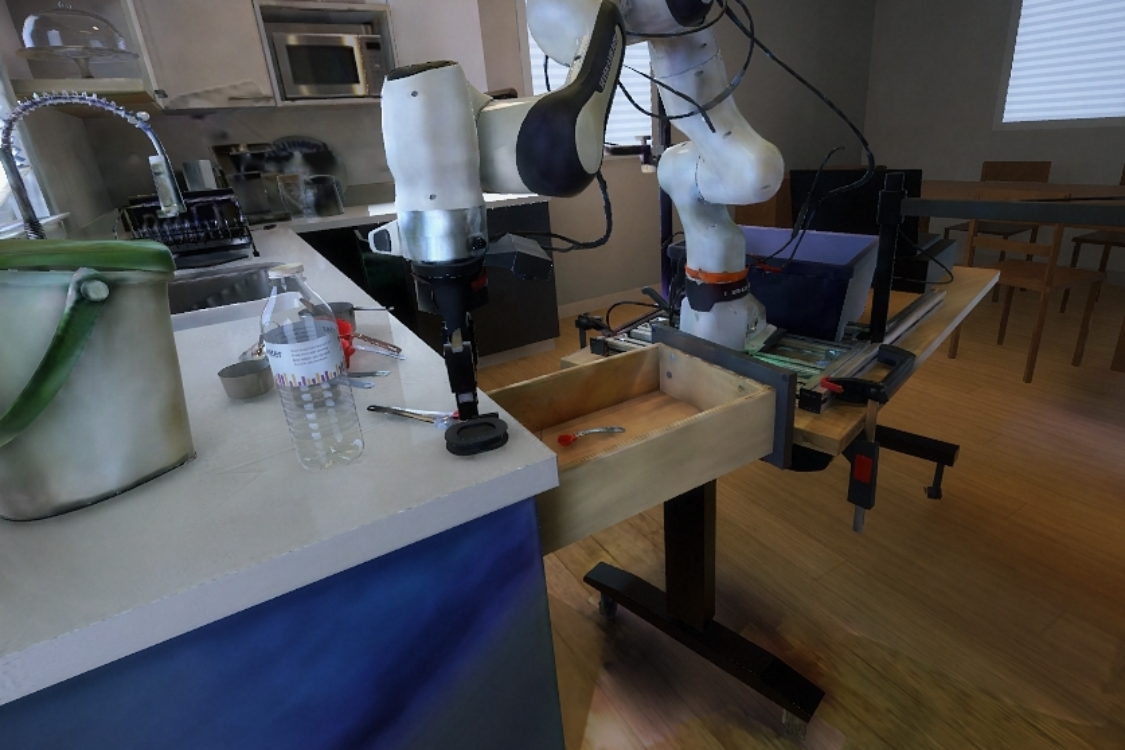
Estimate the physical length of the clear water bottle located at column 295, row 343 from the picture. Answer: My estimate is 0.19 m.
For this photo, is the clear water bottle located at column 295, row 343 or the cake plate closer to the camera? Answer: The clear water bottle.
